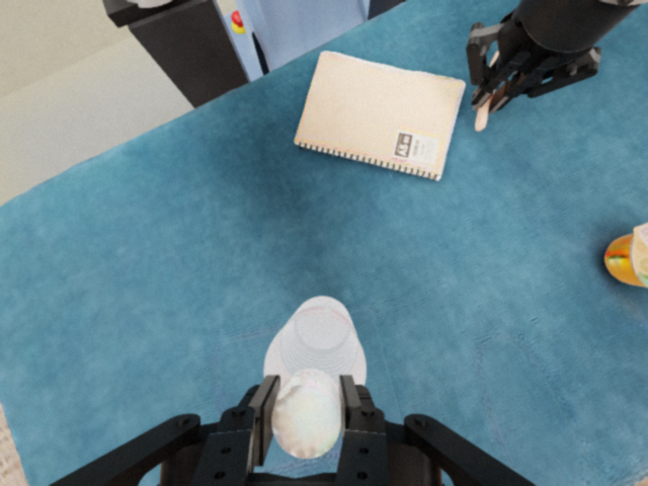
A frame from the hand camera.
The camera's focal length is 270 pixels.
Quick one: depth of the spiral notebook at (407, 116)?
38.8cm
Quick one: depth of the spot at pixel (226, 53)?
53.2cm
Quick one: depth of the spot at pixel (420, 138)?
38.3cm
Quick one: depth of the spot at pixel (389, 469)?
9.2cm
